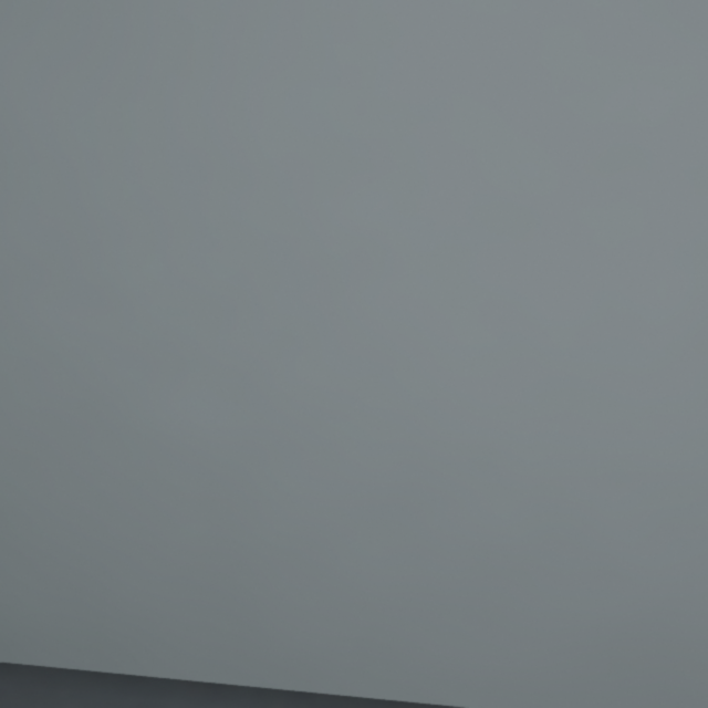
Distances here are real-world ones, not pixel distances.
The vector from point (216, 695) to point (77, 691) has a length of 0.2 meters.
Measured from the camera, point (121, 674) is 4.3 meters away.
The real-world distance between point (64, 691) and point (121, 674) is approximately 0.1 meters.
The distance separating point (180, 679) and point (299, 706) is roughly 0.2 meters.
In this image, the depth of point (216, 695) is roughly 4.3 meters.
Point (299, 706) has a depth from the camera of 4.3 meters.
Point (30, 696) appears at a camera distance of 4.3 meters.
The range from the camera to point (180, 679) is 4.3 meters.
